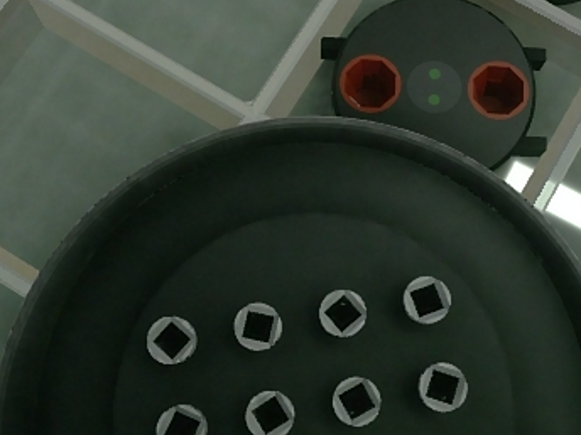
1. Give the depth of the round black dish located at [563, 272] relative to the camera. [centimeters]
The round black dish located at [563, 272] sits about 14.4 centimeters away.
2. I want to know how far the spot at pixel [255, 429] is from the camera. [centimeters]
13.4 centimeters.
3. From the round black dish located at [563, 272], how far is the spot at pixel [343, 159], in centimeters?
approx 4.6 centimeters
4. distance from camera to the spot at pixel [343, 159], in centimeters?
Close to 15.3 centimeters.
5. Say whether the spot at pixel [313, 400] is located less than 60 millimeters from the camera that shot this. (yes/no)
No.
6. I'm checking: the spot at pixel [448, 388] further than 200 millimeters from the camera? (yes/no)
No.
